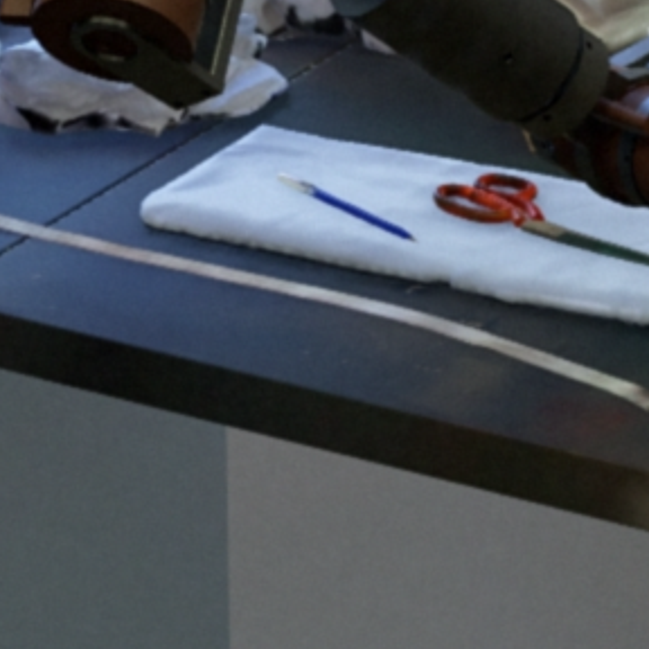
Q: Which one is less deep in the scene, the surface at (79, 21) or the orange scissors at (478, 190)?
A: surface at (79, 21)
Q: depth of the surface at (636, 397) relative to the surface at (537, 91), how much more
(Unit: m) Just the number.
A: 0.34
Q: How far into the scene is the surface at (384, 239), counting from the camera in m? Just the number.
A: 2.74
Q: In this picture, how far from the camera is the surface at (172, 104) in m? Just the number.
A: 2.07
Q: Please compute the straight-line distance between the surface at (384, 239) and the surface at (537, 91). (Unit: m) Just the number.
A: 0.54
